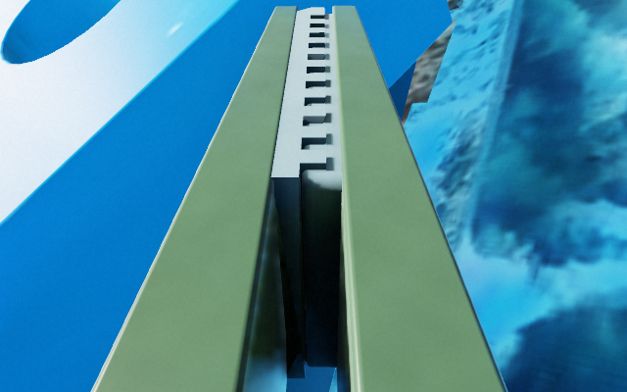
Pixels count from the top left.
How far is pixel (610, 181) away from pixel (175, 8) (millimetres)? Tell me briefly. Straight-line distance, pixel (610, 181) to pixel (175, 8): 101 millimetres.
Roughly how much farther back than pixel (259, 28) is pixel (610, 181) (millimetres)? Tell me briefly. The front-to-back separation from pixel (259, 28) back to pixel (610, 181) is 38 millimetres.
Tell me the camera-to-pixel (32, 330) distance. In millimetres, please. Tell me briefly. The distance between the lens and pixel (32, 330) is 78 millimetres.
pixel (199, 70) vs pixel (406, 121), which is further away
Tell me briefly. Of pixel (199, 70) and pixel (406, 121), the more distant from the viewpoint is pixel (406, 121).
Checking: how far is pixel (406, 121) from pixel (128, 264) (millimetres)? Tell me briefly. The real-world distance between pixel (406, 121) and pixel (128, 264) is approximately 118 millimetres.
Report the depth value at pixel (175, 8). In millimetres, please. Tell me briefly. Pixel (175, 8) sits 81 millimetres from the camera.
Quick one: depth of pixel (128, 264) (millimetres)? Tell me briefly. Pixel (128, 264) appears at a camera distance of 83 millimetres.
